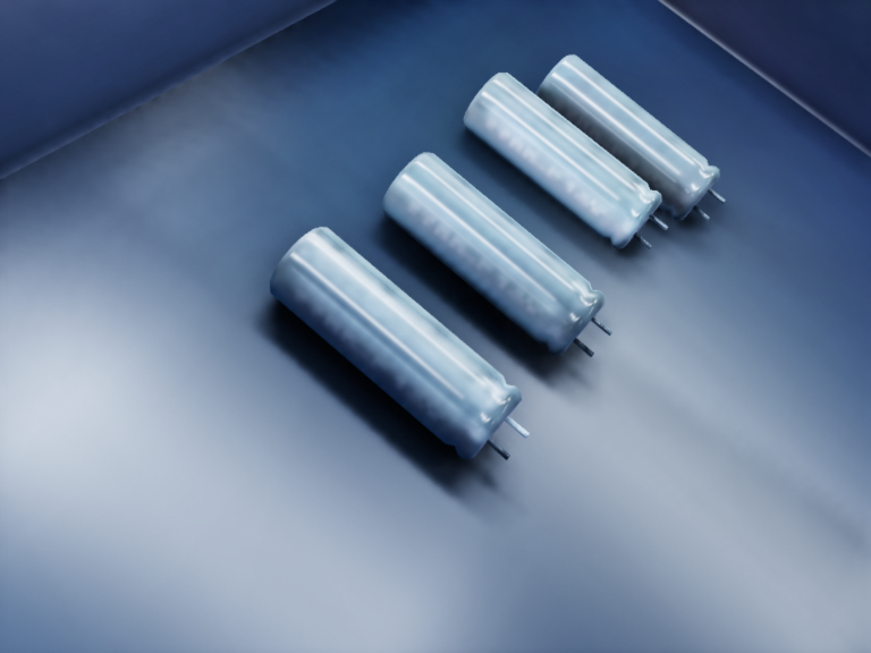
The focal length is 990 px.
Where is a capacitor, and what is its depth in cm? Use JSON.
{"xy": [522, 294], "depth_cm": 16.5}
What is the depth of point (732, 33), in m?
0.264
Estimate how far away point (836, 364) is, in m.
0.202
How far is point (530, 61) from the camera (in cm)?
22.6
